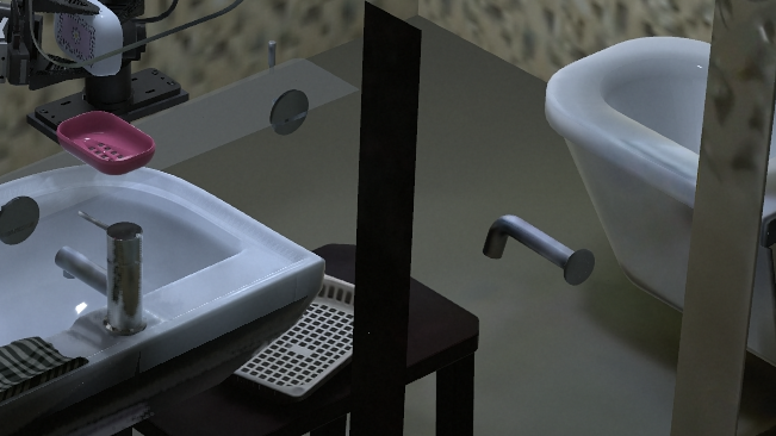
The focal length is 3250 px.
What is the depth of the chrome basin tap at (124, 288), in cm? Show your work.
Real span ≈ 14.0 cm
Edge pixels: (124, 221), (124, 335)
Span in the image = 335 − 221 = 114 px
Distance = focal length × real span ÷ span in the image = 3250 × 14.0 ÷ 114 = 399.1 cm
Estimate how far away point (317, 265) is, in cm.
403.1
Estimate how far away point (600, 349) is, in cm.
535.8
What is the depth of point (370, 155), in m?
3.975
